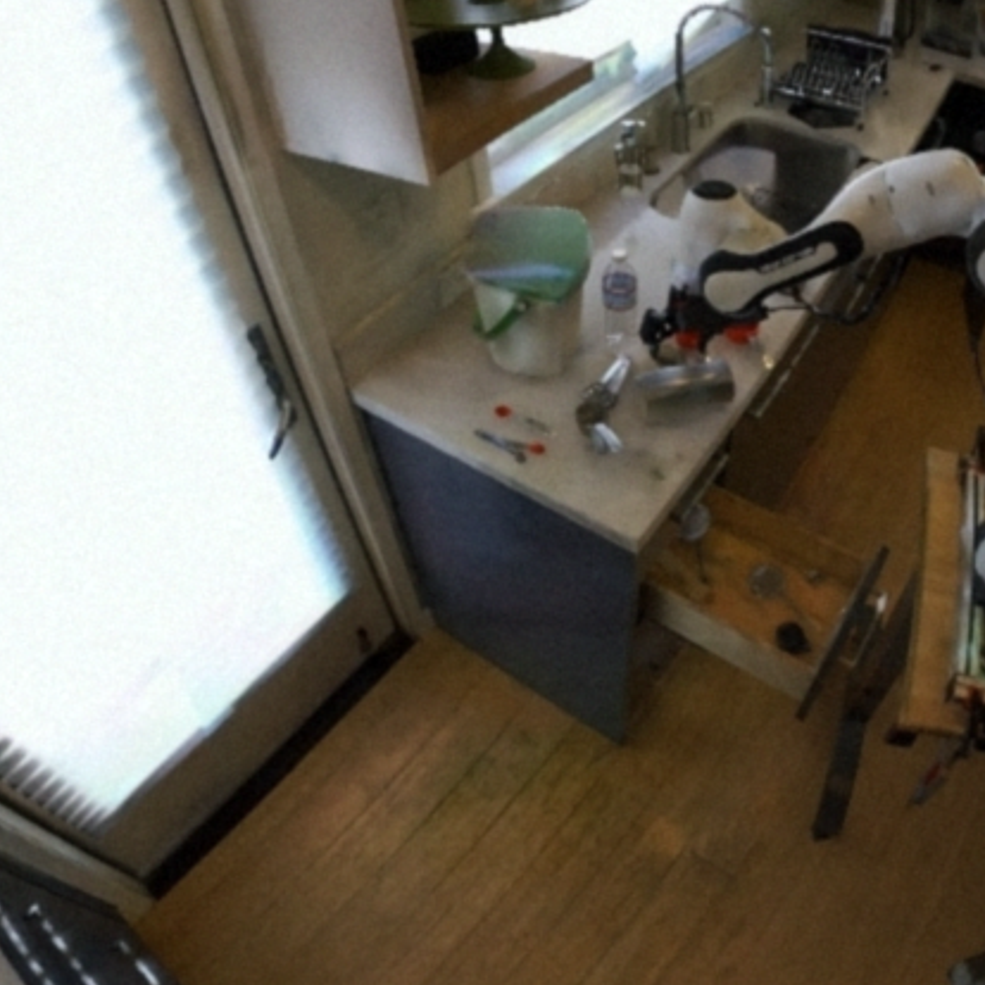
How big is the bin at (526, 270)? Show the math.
Physical size ≈ 31.3 cm
Edge pixels: (525, 206), (525, 375)
Size in pixels = 375 - 206 = 169 px
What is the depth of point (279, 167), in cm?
117.0
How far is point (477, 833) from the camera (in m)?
1.72
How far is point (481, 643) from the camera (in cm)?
197.8
